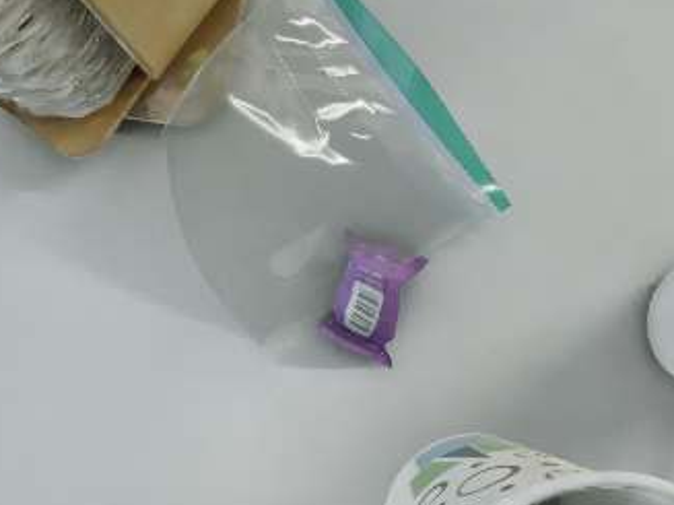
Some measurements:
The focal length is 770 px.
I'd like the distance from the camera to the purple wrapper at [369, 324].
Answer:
About 403 mm.
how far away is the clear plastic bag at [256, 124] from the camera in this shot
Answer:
Looks like 370 mm.
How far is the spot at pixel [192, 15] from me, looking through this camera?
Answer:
It's 377 mm away.
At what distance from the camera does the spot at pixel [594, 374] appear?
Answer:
It's roughly 415 mm from the lens.
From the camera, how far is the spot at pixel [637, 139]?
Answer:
Close to 419 mm.
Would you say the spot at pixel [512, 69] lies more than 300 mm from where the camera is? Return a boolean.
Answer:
true
